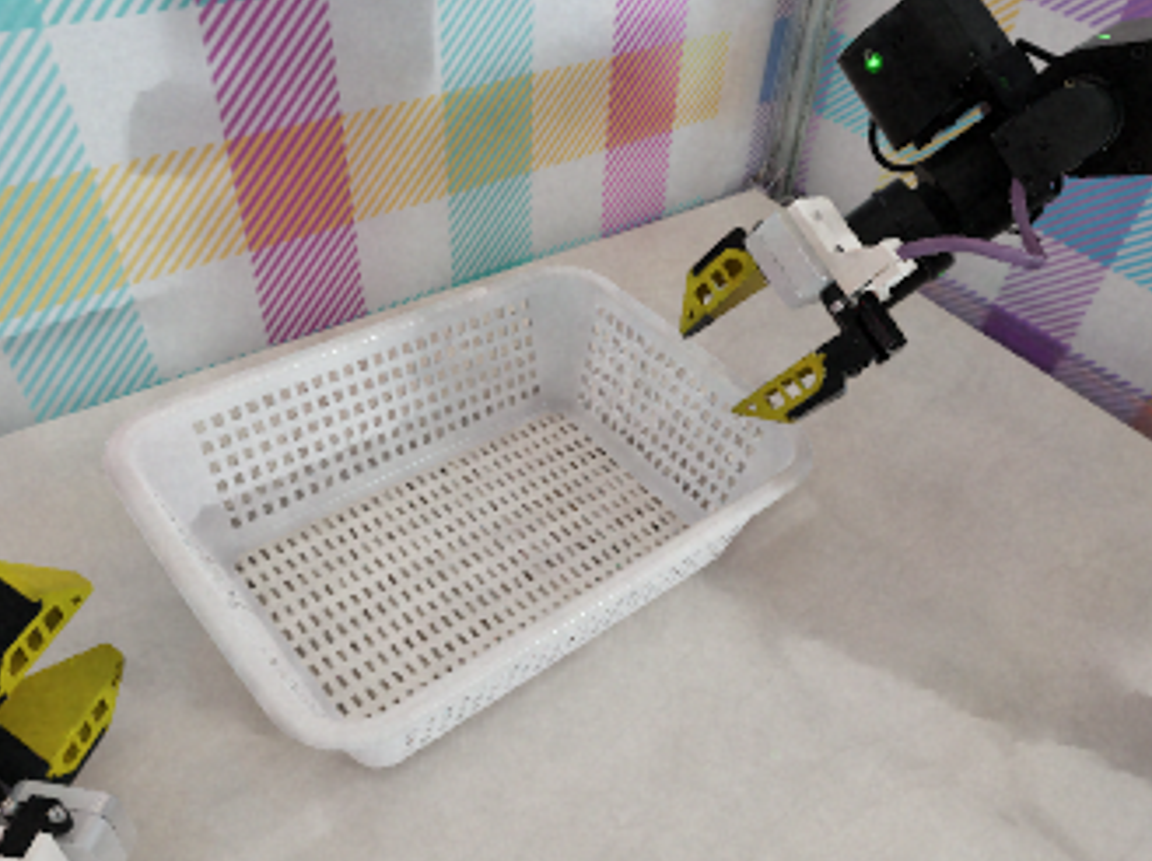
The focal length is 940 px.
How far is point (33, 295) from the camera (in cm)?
62.9
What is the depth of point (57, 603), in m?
0.405
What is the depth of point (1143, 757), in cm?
57.9
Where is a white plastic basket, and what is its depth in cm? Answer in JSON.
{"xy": [180, 512], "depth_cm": 55.8}
